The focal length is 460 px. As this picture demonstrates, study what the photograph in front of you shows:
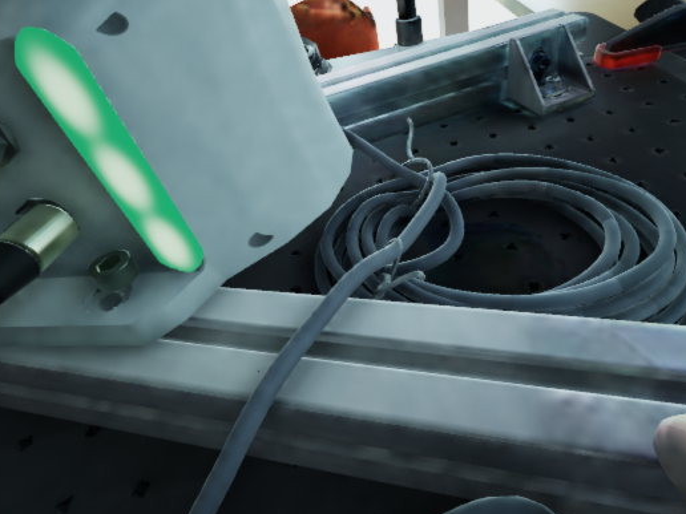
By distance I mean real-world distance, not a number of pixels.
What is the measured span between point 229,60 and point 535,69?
0.773 ft

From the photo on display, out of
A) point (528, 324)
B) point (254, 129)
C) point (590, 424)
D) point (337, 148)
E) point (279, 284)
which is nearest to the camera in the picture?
point (590, 424)

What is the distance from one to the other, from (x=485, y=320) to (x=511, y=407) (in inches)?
1.06

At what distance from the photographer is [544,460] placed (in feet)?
0.348

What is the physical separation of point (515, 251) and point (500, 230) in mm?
16

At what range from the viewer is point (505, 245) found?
0.205 meters

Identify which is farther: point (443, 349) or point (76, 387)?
point (76, 387)

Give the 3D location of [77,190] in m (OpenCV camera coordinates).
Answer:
(-0.080, -0.020, 0.142)

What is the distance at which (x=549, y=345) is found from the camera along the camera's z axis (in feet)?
0.395

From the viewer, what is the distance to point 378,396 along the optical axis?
0.395 ft

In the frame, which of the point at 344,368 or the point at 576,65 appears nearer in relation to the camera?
the point at 344,368

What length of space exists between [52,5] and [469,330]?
13.5 centimetres

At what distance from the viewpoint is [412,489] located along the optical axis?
13.9cm

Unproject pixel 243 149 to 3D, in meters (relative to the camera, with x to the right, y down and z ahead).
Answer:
(-0.033, -0.036, 0.152)

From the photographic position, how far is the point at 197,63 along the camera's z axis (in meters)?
0.135

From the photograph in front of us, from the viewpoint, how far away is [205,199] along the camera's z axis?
14.8cm

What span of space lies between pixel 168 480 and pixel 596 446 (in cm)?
13.1

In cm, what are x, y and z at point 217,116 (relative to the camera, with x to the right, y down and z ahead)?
(-3.9, -4.4, 14.3)

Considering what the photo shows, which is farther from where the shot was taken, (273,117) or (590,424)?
(273,117)

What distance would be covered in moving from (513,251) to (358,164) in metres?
0.120

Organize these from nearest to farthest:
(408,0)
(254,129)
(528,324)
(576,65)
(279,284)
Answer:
(528,324) < (254,129) < (279,284) < (576,65) < (408,0)

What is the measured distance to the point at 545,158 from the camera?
21.3 centimetres

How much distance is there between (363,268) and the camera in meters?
0.147
